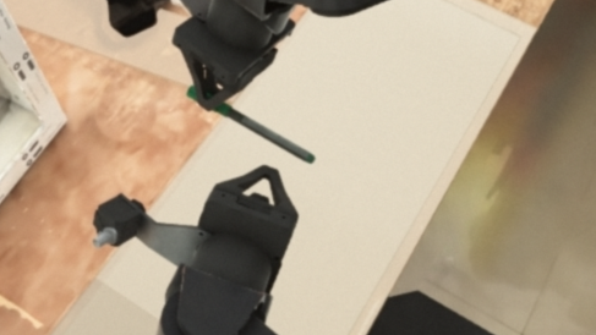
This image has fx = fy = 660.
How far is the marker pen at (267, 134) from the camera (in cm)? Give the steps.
Real size ≈ 9.5 cm
Edges: (227, 111), (314, 161)
Size in pixels = √((314 − 227)² + (161 − 111)²) = 100 px
Depth = focal length × real size / size in pixels = 660 × 9.5 / 100 = 62.7 cm
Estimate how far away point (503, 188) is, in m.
1.701
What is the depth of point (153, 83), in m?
0.742
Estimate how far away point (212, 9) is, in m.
0.539
